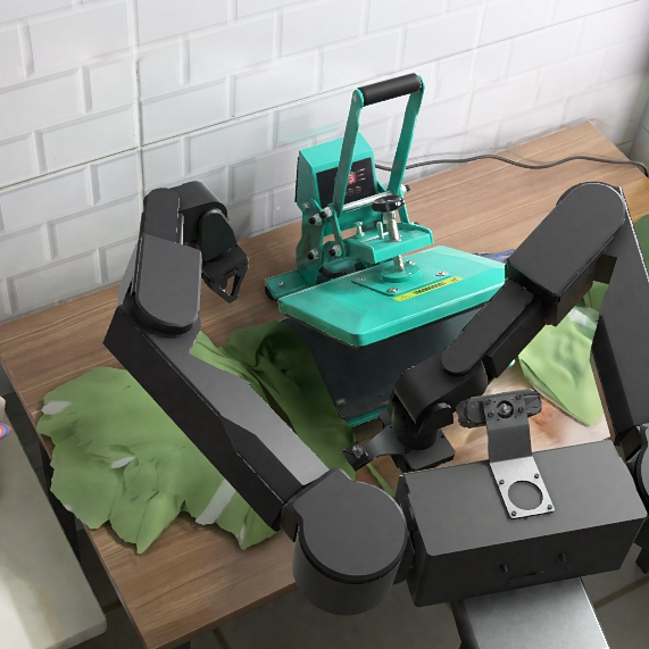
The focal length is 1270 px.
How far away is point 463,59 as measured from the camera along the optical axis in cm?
217.0

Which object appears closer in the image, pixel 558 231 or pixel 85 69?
pixel 558 231

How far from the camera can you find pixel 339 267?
6.924 ft

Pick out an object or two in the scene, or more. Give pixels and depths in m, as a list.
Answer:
- teal heat press (363, 329): 1.738 m

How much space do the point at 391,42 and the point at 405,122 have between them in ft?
0.944

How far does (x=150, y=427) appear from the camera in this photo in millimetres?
1805

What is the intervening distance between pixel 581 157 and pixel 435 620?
3.172 feet

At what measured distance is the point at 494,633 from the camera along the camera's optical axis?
144.2cm

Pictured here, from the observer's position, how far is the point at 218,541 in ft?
5.823

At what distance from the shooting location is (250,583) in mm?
1735

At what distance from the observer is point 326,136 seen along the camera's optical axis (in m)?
2.135

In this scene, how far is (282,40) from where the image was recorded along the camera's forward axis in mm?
1934

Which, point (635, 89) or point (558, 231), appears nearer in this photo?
point (558, 231)

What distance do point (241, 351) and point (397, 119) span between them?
1.705 feet

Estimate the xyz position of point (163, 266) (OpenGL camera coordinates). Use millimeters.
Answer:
(-202, 72, -1586)

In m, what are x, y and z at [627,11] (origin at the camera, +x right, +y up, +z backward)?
(0.549, 0.566, -2.302)

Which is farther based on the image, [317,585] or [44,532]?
[44,532]

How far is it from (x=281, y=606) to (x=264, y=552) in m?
0.829
